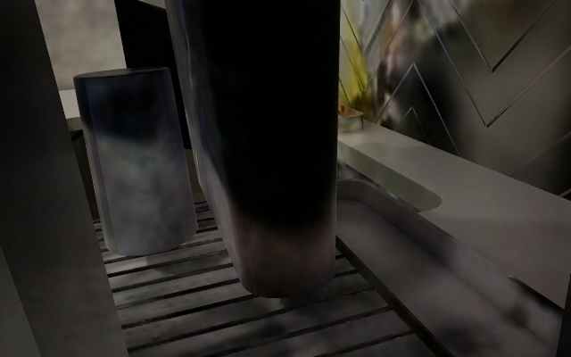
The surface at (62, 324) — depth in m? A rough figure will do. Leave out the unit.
0.06
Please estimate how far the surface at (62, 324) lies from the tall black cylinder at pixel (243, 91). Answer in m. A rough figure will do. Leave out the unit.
0.13
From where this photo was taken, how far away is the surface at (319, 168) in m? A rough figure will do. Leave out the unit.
0.20
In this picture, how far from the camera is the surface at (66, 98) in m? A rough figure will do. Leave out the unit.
1.29
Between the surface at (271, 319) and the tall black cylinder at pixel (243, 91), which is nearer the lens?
tall black cylinder at pixel (243, 91)
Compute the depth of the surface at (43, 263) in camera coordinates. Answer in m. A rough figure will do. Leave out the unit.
0.06
